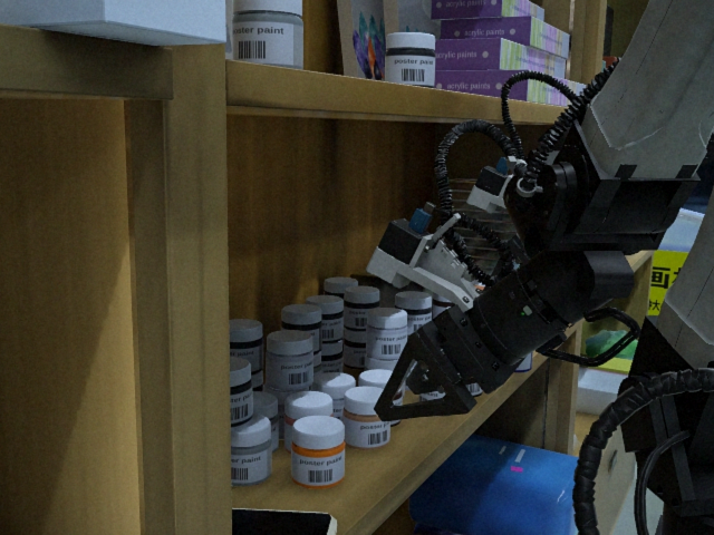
Compute the depth of the paint jar near (278, 377) in camera coordinates. Report lengths in m.
0.748 m

Of the spot at (668, 460) and the spot at (550, 522), which is a longer way from the camera?
The spot at (550, 522)

i need the depth for the spot at (455, 293)
Report lengths in m.
0.551 m

How far would I have to move to get from the spot at (570, 112) to the paint jar near (278, 377) in a straight line in m?
0.411 m

depth from camera for the spot at (609, 357)
Report lengths in m.
0.513 m

The spot at (570, 112) closer than 0.2 m to the lens? Reply YES or NO.
NO

Who is nearer to the camera, the spot at (706, 270) or the spot at (476, 440)?
The spot at (706, 270)

Please determine how far apart the spot at (706, 270) and the spot at (609, 357) are. Report lengths in m.
0.177 m

